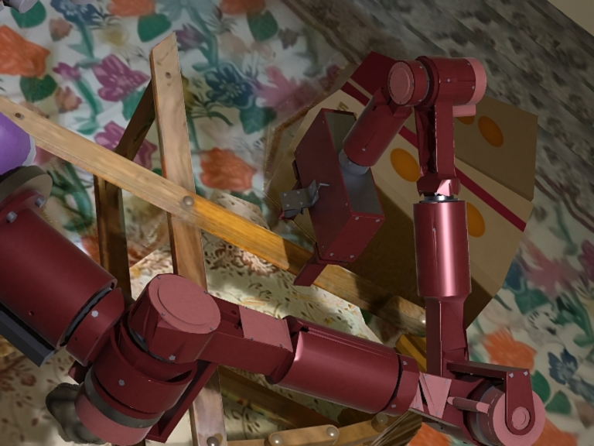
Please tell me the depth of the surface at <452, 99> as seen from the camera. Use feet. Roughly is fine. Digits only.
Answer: 6
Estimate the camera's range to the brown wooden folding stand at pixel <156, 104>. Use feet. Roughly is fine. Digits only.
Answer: 7
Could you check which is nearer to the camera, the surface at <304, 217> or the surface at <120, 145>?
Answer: surface at <120, 145>
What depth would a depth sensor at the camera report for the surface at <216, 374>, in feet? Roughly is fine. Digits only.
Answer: 6
